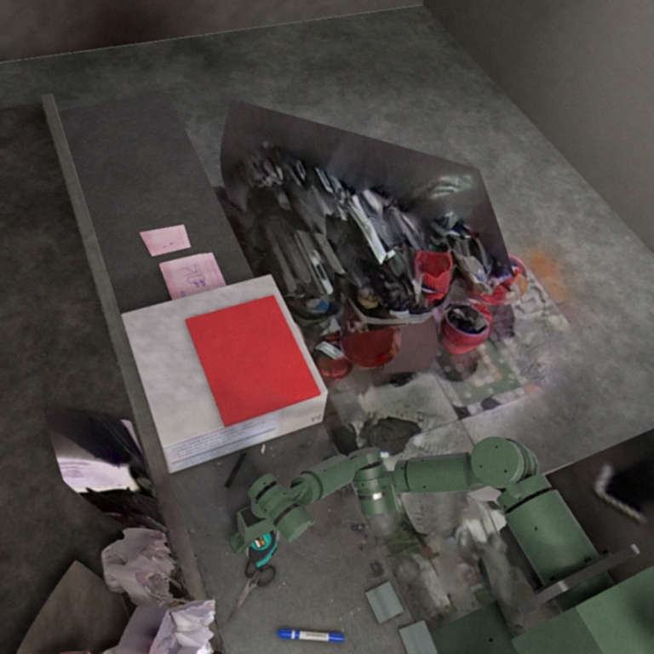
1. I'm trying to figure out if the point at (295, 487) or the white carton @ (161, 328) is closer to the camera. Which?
The point at (295, 487) sits closer.
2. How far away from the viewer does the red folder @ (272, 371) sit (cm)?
It's 158 centimeters away.
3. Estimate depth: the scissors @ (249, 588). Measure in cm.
It's about 143 centimeters away.
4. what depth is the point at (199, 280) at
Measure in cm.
The camera is 193 centimeters from the point at (199, 280).
